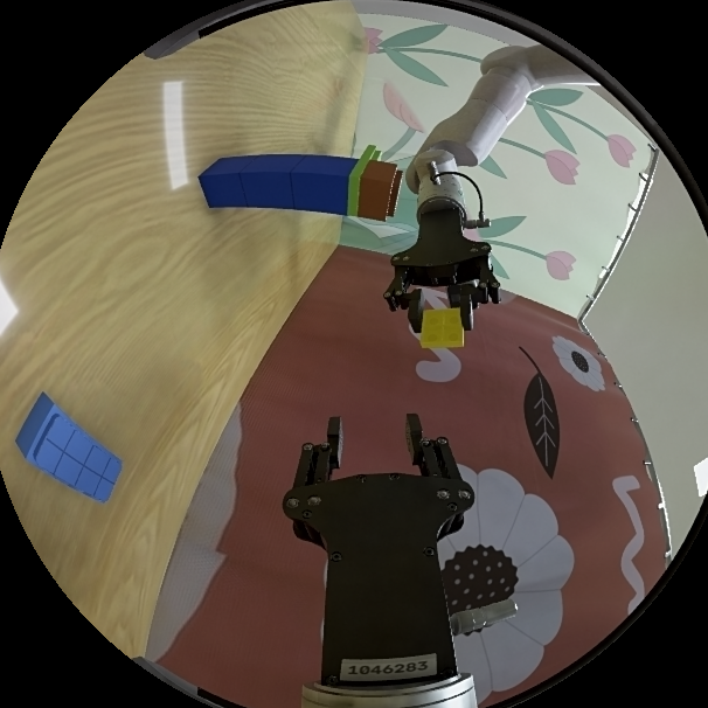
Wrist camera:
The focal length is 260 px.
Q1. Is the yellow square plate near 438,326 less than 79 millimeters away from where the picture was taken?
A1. No.

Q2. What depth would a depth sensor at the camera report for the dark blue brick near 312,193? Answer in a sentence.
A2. In this image, the depth of the dark blue brick near 312,193 is roughly 146 millimeters.

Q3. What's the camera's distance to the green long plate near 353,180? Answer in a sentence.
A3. From the lens, the green long plate near 353,180 is about 133 millimeters away.

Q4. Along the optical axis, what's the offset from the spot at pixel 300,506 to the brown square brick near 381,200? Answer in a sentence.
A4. Along the viewing axis, the brown square brick near 381,200 lies beyond the spot at pixel 300,506 by 40 millimeters.

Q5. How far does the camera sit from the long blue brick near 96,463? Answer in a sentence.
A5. Measured from the camera, the long blue brick near 96,463 is 80 millimeters away.

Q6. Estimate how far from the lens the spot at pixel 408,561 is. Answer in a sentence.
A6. The z-distance from the camera to the spot at pixel 408,561 is 75 millimeters.

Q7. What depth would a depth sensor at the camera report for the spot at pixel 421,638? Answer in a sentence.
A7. The camera sees the spot at pixel 421,638 at a depth of 45 millimeters.

